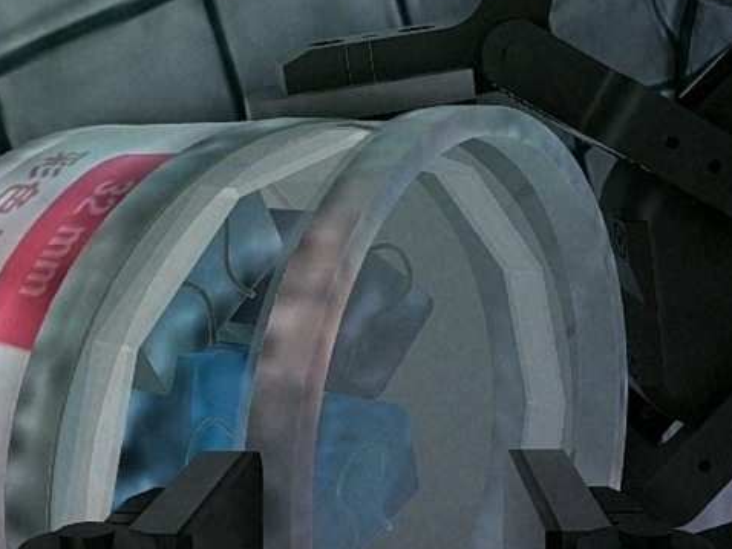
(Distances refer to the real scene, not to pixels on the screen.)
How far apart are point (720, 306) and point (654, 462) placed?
31mm

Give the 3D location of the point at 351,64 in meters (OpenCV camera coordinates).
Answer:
(-0.002, -0.035, 0.230)

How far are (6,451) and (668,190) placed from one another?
12.5cm

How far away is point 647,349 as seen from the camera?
0.248m

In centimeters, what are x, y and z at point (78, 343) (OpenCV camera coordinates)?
(-3.5, 0.8, 16.7)

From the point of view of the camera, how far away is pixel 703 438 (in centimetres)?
24.6

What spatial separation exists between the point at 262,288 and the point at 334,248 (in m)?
0.042

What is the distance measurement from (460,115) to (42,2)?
2.82 inches

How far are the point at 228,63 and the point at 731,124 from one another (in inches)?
3.54

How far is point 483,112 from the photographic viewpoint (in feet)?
0.653

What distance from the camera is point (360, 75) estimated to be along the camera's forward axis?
231mm

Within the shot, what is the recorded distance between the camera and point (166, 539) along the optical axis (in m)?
0.130

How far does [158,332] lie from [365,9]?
0.106 m

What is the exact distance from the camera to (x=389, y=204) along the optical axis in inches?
7.07

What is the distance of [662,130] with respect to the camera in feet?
0.760

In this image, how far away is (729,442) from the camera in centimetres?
24.8

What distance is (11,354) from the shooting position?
176 millimetres

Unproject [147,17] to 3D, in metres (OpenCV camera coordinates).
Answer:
(-0.037, -0.044, 0.234)
